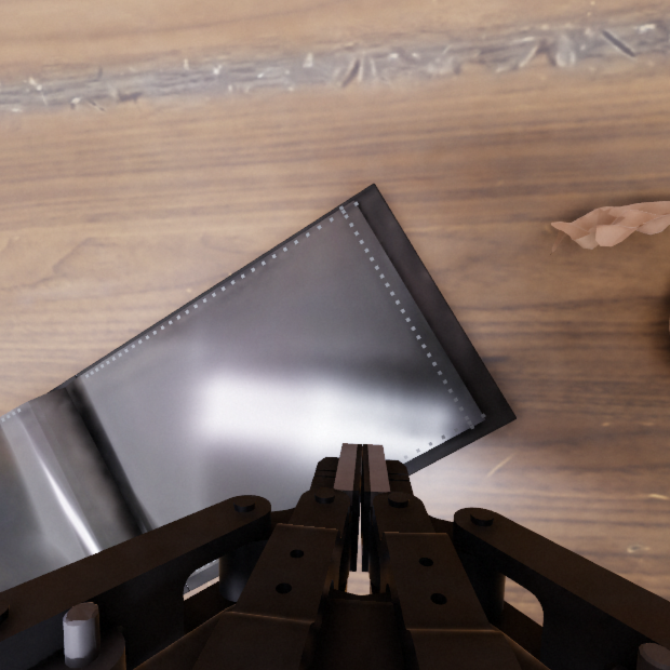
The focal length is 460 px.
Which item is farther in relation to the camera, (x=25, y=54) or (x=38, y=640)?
(x=25, y=54)

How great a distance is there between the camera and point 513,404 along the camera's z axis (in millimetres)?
201

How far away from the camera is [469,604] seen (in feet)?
0.223

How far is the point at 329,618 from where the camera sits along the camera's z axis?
2.86 inches

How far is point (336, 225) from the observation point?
0.206m

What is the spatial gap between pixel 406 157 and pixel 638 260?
10.8 cm

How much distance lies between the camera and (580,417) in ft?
0.644

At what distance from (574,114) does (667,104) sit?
36 millimetres

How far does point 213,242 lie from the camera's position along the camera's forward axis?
22.2 centimetres

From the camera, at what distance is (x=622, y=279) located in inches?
7.58

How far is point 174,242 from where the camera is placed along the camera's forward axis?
22.5cm

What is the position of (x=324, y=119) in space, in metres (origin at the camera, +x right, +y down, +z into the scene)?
(-0.005, -0.100, 0.212)

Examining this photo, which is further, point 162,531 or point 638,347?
point 638,347

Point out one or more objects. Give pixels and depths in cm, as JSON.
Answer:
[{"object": "brown wrap roll", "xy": [648, 217], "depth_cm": 15.1}]

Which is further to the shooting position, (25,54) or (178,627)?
(25,54)

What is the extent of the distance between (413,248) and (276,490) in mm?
128

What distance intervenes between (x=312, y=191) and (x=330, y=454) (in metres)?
0.122

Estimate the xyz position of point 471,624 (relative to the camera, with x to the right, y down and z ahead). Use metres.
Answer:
(0.019, 0.040, 0.064)
